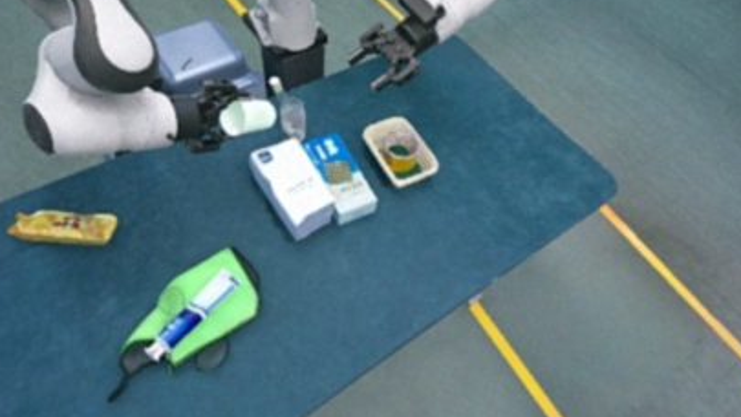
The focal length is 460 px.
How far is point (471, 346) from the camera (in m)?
1.680
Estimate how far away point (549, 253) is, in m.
1.938
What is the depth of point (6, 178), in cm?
182.6
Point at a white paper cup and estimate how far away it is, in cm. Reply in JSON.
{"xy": [235, 121], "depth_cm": 88.9}
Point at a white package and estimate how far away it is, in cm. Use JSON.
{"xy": [297, 181], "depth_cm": 97.6}
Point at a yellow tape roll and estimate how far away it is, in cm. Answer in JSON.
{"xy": [397, 165], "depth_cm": 109.1}
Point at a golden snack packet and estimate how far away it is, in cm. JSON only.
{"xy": [44, 231], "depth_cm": 89.8}
